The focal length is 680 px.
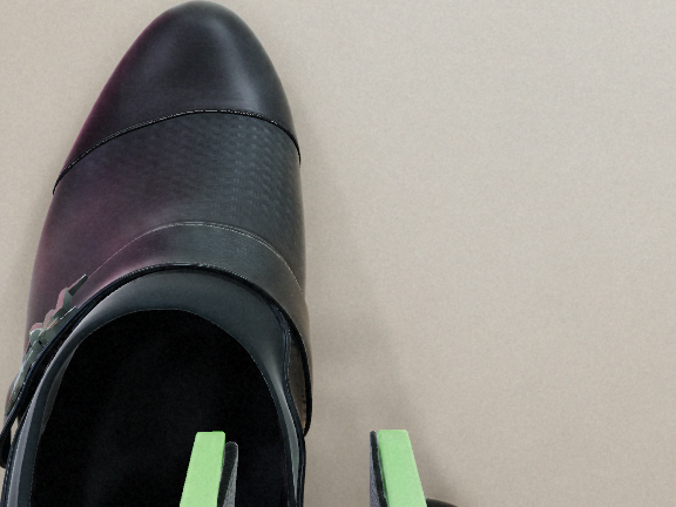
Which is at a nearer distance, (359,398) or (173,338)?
(173,338)

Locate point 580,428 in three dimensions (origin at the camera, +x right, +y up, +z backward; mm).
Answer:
(92, -67, -265)

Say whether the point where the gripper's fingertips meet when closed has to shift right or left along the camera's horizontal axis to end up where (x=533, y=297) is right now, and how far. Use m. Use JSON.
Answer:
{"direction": "right", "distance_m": 0.088}

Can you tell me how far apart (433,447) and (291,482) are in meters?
0.11

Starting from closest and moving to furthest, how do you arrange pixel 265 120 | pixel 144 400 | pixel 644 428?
pixel 144 400 < pixel 265 120 < pixel 644 428

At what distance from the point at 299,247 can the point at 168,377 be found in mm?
65

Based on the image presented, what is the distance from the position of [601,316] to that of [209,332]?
0.524 ft

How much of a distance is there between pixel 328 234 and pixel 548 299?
94 millimetres

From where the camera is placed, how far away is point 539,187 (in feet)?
0.98

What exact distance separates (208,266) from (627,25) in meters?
0.27

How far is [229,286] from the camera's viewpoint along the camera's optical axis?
6.43 inches

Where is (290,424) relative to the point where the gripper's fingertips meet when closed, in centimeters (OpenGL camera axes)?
(-0.3, 1.0, -0.1)

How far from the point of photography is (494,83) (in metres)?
0.32

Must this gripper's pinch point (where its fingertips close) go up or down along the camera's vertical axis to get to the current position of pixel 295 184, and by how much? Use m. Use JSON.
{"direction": "up", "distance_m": 0.074}

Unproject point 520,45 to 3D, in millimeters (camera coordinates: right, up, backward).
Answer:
(86, 99, -326)

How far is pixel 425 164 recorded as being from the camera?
0.967ft

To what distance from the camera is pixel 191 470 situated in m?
0.14

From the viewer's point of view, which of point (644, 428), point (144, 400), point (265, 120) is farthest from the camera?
point (644, 428)

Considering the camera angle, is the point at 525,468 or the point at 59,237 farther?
the point at 525,468

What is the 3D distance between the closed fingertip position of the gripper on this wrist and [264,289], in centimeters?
4.4

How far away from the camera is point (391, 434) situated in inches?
6.08

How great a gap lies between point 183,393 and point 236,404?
0.81 inches

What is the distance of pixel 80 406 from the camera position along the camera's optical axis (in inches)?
8.42

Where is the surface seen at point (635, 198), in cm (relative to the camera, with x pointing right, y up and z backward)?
(13.0, 2.4, -30.5)

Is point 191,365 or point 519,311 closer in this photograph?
point 191,365

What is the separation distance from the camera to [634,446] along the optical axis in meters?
0.27

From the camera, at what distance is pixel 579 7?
340 millimetres
